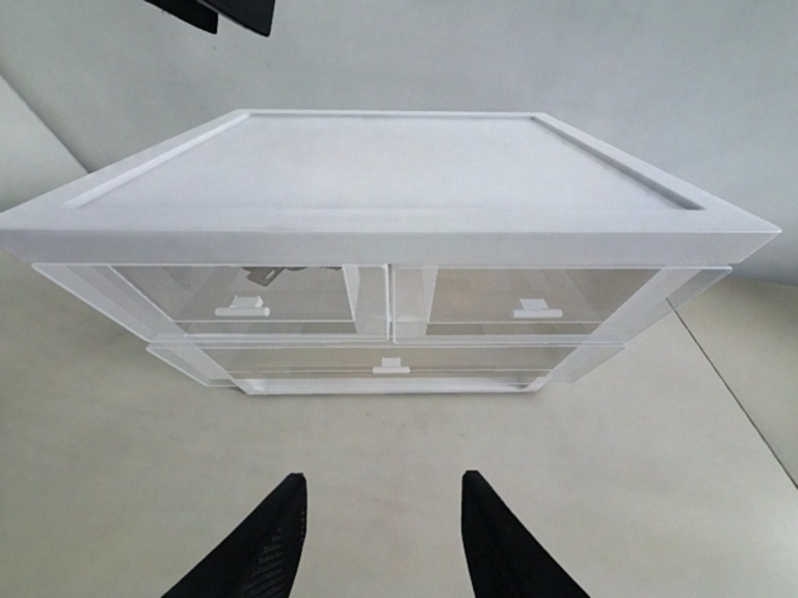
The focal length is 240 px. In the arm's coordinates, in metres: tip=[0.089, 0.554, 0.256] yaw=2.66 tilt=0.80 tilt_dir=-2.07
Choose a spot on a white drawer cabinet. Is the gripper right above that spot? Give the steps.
White drawer cabinet: at (497, 230)
Where the gripper would land: (391, 507)
Offset right in the image ≈ 0.046 m
Offset up in the image ≈ 0.086 m
Image right, in the arm's axes = (cos(yaw), sin(yaw)) = (cos(2.66), sin(2.66)) = (-0.886, 0.463)
Image up, in the arm's axes = (-sin(yaw), cos(yaw)) = (-0.463, -0.886)
Move = offset right · image right + offset up · image up = 0.046 · (-0.886, 0.463) + 0.086 · (-0.463, -0.886) = (-0.081, -0.055) m
Goal = tip + move = (0.089, 0.554) + (-0.081, -0.055) = (0.008, 0.499) m
Distance to move = √((-0.081)² + (-0.055)²) = 0.098 m
Lined up (within 0.02 m)? 0.098 ≥ 0.02, so no
